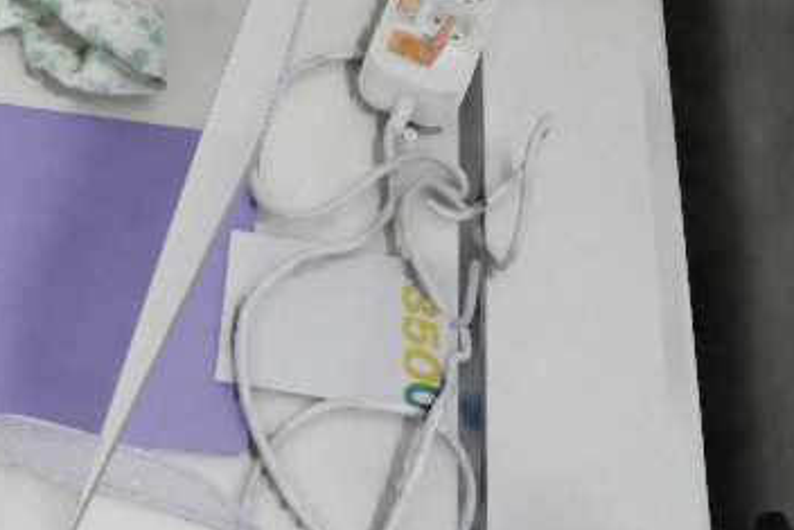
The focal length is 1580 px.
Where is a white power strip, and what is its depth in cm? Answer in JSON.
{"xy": [425, 34], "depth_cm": 111.9}
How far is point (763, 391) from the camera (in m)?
1.089
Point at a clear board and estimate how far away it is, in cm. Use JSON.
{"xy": [235, 159], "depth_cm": 68.1}
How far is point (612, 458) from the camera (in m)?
1.041
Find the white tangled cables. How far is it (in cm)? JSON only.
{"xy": [274, 210], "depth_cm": 104.9}
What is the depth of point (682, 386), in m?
1.082
